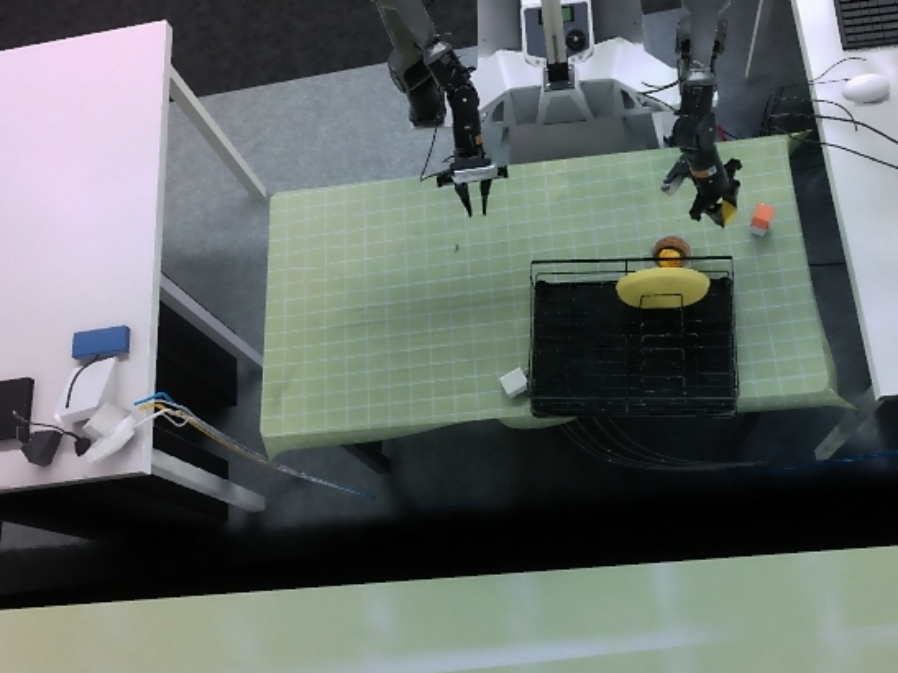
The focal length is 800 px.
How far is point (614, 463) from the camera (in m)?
2.289
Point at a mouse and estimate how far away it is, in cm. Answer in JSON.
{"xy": [861, 92], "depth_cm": 169.1}
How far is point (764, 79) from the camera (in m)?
2.608
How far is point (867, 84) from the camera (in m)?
1.686
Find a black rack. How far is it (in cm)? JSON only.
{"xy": [545, 357], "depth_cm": 168.8}
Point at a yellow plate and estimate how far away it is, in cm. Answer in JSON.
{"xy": [641, 283], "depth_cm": 153.8}
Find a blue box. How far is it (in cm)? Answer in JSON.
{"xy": [84, 350], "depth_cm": 177.5}
